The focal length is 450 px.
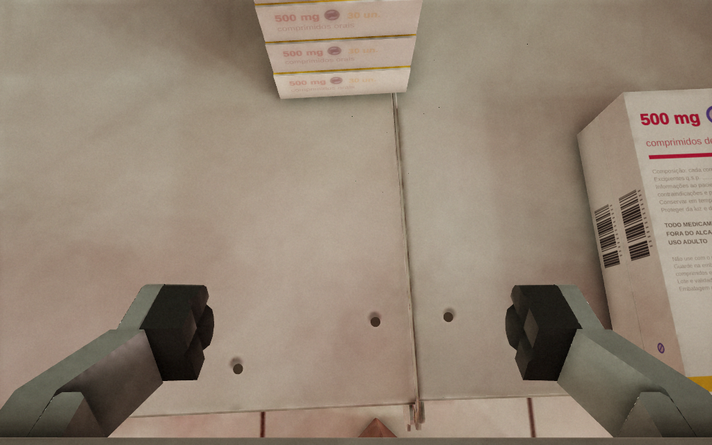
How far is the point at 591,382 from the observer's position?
0.323ft

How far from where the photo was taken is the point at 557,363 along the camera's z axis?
10.5 centimetres

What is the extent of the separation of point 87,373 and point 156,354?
1.6cm

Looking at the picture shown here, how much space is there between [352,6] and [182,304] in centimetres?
14.2

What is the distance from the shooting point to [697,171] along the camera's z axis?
0.190 m

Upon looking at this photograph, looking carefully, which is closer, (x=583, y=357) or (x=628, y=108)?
(x=583, y=357)

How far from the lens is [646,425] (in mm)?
80

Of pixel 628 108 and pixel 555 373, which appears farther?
pixel 628 108

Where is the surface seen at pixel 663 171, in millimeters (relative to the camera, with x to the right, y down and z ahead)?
(130, -22, 190)

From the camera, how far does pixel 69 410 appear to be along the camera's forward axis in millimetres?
80

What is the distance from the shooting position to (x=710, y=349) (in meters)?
0.171

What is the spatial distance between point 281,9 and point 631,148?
161mm

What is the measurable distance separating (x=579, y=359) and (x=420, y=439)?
1.98 inches

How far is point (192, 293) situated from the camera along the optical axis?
0.108m

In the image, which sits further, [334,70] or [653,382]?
[334,70]

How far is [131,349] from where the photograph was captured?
9.7cm

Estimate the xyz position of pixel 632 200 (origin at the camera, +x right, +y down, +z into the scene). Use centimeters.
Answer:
(12.1, -1.0, 19.6)

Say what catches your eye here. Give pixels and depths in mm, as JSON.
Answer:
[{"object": "white medicine box", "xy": [343, 47], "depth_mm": 210}]
